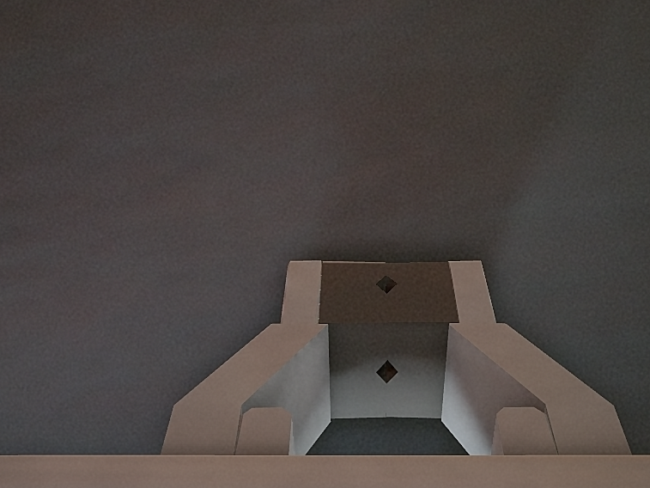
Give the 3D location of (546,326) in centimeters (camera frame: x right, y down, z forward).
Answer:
(3.6, 1.3, 13.1)

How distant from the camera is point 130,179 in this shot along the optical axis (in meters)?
0.141

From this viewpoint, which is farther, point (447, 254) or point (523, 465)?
point (447, 254)

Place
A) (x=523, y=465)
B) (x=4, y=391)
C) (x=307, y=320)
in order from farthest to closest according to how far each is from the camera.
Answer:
(x=4, y=391) > (x=307, y=320) > (x=523, y=465)

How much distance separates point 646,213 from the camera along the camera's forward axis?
0.137m

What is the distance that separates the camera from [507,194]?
0.138m

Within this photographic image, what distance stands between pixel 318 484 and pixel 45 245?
0.268 ft

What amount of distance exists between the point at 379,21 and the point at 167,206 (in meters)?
0.052

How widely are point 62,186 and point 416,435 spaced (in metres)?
0.073

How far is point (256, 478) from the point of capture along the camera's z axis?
74 mm

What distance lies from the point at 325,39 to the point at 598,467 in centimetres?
9.8

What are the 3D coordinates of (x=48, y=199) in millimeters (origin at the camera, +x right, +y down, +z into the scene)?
(-47, -8, 140)

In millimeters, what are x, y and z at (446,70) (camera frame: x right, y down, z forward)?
(22, -32, 147)

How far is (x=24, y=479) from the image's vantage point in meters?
0.075

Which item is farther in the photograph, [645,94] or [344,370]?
[645,94]

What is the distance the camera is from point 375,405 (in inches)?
4.55

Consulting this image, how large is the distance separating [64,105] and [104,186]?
0.058ft

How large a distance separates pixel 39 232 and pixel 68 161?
13mm

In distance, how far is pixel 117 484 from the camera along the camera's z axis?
7.4 centimetres

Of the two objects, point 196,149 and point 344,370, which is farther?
point 196,149

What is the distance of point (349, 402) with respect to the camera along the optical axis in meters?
0.115

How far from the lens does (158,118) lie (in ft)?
0.473

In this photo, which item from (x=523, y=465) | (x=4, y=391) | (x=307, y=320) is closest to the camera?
(x=523, y=465)
